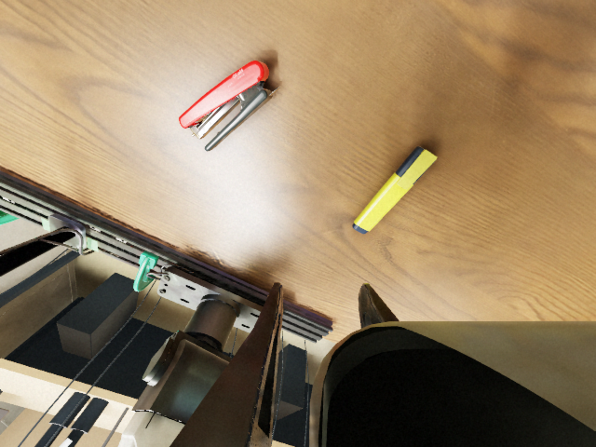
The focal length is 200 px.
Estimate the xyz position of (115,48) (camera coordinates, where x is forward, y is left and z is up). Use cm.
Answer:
(19.6, 17.7, 16.9)

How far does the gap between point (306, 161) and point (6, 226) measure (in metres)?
1.675

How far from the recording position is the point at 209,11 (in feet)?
0.573

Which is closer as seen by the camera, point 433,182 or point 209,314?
point 433,182

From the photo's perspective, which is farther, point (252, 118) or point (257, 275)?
point (257, 275)

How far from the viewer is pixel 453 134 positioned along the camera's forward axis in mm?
204

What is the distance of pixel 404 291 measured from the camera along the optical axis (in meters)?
0.330

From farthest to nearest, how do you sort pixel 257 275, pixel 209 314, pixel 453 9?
pixel 257 275 → pixel 209 314 → pixel 453 9

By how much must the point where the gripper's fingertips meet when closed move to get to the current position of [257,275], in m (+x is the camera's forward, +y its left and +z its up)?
(0.227, 0.082, -0.050)

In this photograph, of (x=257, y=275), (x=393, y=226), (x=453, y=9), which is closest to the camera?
(x=453, y=9)

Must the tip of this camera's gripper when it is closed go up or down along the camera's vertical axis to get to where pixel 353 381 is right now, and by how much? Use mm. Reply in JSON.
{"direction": "up", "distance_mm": 27}

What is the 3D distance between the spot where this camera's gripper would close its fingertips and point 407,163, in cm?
17.1

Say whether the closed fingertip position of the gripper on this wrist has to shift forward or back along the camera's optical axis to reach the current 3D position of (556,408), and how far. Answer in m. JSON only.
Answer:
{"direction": "back", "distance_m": 0.102}

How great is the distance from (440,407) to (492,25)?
0.877ft

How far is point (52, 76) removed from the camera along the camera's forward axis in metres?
0.215

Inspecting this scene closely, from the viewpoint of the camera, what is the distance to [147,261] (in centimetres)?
31.0

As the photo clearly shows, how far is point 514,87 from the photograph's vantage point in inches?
7.08

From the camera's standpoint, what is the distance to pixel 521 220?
0.245 meters

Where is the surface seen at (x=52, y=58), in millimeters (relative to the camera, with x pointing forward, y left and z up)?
(206, 249, 168)

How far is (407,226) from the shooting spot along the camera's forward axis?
0.266 meters

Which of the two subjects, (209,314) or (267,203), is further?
(209,314)

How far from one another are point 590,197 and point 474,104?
180 millimetres

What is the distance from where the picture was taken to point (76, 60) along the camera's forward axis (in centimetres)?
20.5

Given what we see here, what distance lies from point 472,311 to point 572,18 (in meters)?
0.363

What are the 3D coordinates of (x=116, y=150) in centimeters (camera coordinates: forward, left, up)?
(25.2, 22.5, 9.1)

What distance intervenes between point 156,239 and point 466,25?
1.438 feet

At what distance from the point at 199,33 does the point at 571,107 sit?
0.343 metres
